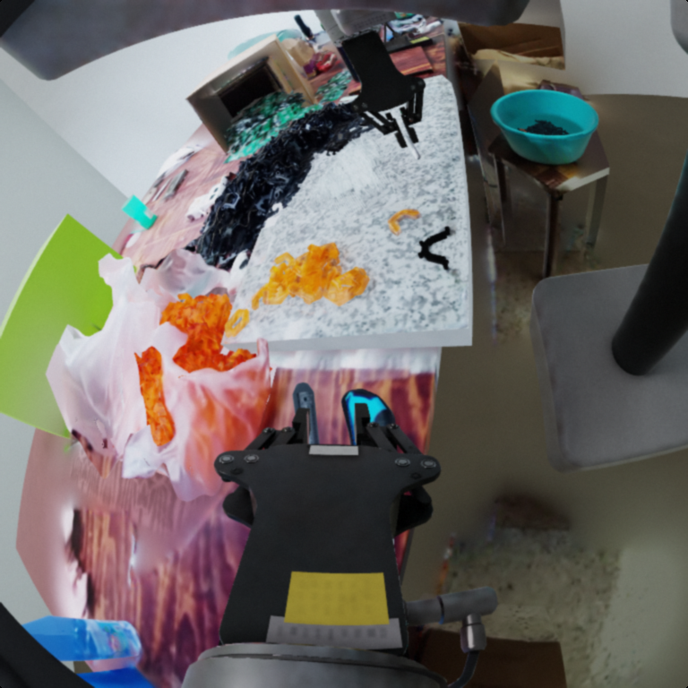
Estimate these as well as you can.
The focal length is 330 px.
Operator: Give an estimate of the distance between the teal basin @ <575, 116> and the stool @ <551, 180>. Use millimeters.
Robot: 280 mm
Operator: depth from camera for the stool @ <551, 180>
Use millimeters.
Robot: 653 mm
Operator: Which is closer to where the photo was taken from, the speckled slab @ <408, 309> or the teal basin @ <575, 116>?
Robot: The speckled slab
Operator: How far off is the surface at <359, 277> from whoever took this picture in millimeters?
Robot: 336 mm
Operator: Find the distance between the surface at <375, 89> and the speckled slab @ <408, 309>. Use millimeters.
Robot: 252 mm
